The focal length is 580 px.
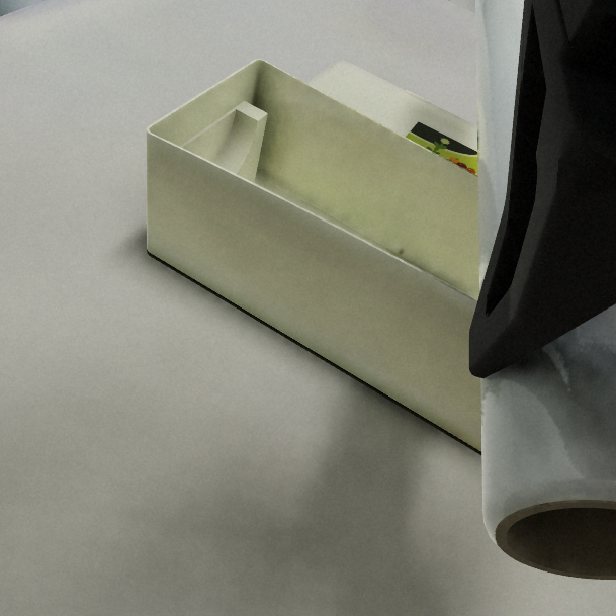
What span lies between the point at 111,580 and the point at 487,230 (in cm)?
15.8

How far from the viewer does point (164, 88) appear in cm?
36.1

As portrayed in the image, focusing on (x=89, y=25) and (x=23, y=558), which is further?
(x=89, y=25)

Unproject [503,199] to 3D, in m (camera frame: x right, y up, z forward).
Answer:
(0.054, 0.030, 0.161)

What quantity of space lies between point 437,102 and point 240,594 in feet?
1.181

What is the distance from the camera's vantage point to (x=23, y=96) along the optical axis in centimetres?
32.6

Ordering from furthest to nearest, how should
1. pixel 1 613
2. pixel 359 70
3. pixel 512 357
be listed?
pixel 359 70, pixel 1 613, pixel 512 357

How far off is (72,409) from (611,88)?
0.203 metres

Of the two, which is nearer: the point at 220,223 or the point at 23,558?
the point at 23,558

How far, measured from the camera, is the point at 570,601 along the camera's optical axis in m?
0.215

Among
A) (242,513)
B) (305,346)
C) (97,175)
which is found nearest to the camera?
(242,513)

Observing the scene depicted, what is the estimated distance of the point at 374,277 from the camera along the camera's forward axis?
0.219 meters

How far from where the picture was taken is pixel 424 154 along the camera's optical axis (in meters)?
0.262

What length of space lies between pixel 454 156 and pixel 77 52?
0.242m

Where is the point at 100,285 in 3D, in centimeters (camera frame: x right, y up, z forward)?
(-9.2, 1.0, 25.7)

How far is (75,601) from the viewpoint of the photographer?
7.05 inches

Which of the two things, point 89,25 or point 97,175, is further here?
point 89,25

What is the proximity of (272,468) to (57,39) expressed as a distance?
0.309 metres

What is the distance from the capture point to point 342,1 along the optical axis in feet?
1.643

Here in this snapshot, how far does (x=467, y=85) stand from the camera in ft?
1.494

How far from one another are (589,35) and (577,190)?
2.3 cm

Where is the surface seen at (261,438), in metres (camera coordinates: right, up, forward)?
(-0.018, -0.051, 0.228)

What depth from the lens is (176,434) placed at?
0.221m
